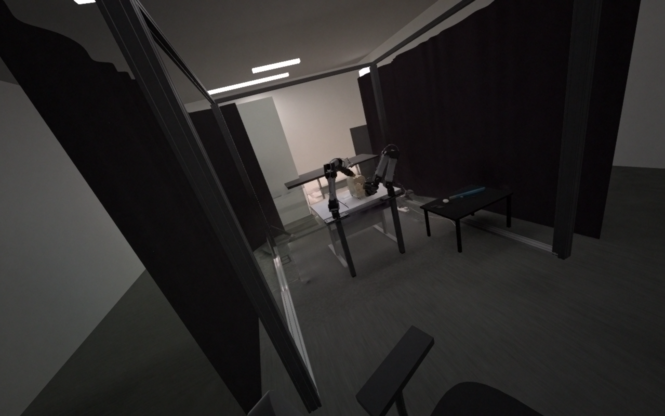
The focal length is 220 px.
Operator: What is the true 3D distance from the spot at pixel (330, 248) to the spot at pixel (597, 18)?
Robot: 243.6 cm
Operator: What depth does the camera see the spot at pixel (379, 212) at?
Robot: 246.4 cm
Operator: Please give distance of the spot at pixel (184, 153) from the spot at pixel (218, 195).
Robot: 16.0 cm
